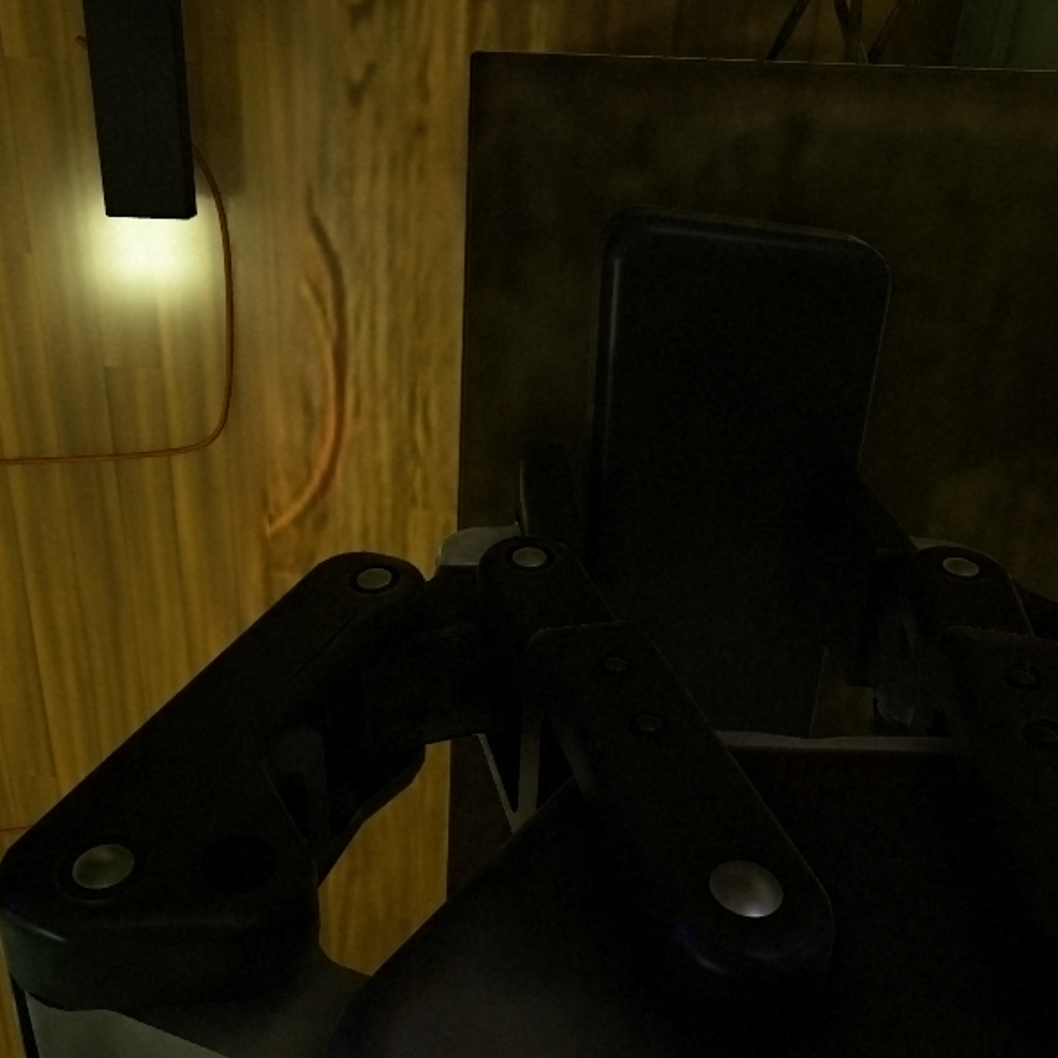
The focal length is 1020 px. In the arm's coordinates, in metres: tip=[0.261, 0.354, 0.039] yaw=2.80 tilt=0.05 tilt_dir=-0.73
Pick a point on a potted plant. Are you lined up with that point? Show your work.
Potted plant: pixel (850, 38)
Spot straight below the gripper: (663, 460)
Offset right in the picture ≈ 0.110 m
Offset up in the picture ≈ 0.073 m
Picture right, in the arm's axes = (cos(yaw), sin(yaw)) = (cos(2.80), sin(2.80)) = (-0.942, 0.335)
Picture up, in the arm's axes = (-sin(yaw), cos(yaw)) = (-0.335, -0.942)
Move = offset right × picture right + offset up × picture up = 0.110 × (-0.942, 0.335) + 0.073 × (-0.335, -0.942) = (-0.128, -0.032) m
Target = tip + move = (0.261, 0.354) + (-0.128, -0.032) = (0.133, 0.322) m
Length of the move = √((-0.128)² + (-0.032)²) = 0.132 m
Lined up (within 0.02 m)? 0.132 ≥ 0.02, so no
